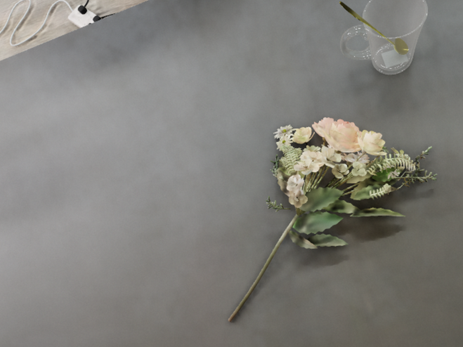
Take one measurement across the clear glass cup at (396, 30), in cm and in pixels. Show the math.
True span ≈ 8.1 cm
Edge pixels: (362, 15), (417, 40)
Span in the image = √((417 − 362)² + (40 − 15)²) = 60 px
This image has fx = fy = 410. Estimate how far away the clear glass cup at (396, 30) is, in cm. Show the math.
Distance = focal length × true span / span in the image = 410 × 8.1 / 60 = 55.4 cm
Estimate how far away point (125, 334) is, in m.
0.619
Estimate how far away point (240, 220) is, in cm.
62.3
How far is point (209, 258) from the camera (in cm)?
61.8
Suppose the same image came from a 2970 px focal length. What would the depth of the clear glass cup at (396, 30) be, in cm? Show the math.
Distance = focal length × true span / span in the image = 2970 × 8.1 / 60 = 400.9 cm
